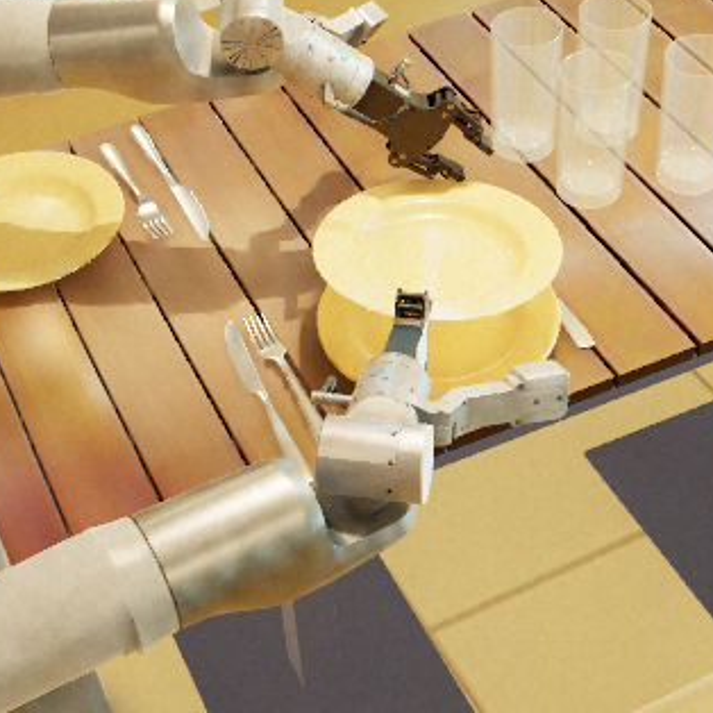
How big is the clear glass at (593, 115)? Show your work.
Physical span ≈ 16.3 cm
Opposite edges: (588, 208), (598, 47)
Apparent span = sqrt((598 - 588)^2 + (208 - 47)^2) = 161 px
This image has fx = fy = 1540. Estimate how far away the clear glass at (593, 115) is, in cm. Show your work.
Depth = focal length * physical span / apparent span = 1540 * 16.3 / 161 = 155.9 cm
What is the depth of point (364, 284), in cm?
138.3
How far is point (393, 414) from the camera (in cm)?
114.2
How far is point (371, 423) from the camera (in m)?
1.111
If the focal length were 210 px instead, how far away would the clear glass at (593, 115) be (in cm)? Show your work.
Depth = focal length * physical span / apparent span = 210 * 16.3 / 161 = 21.3 cm
